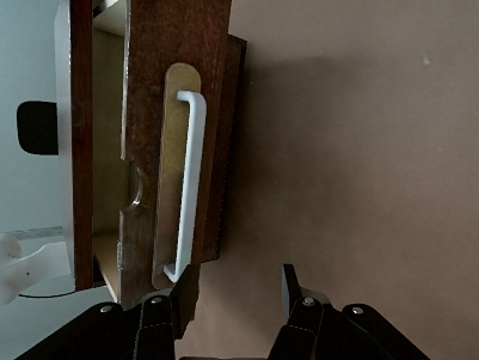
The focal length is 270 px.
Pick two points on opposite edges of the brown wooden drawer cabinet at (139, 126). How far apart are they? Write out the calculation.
Actual size ≈ 25.6 cm
Endpoints: (57, 129), (236, 123)
Size in the image = sqrt((236 - 57)^2 + (129 - 123)^2) = 179 px
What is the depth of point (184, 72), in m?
0.21
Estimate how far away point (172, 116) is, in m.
0.21
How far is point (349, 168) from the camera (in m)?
0.26
